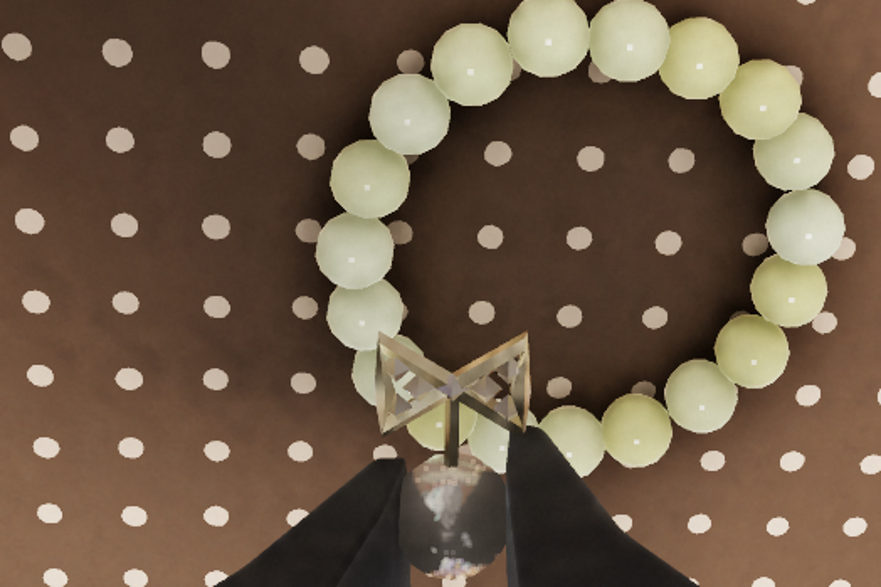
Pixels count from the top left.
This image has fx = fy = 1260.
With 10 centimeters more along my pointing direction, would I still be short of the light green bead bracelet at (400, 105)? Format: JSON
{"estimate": false}
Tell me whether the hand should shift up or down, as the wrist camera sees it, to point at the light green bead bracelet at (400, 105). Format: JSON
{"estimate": "up"}
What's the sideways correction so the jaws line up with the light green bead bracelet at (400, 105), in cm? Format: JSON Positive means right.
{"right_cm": -0.9}
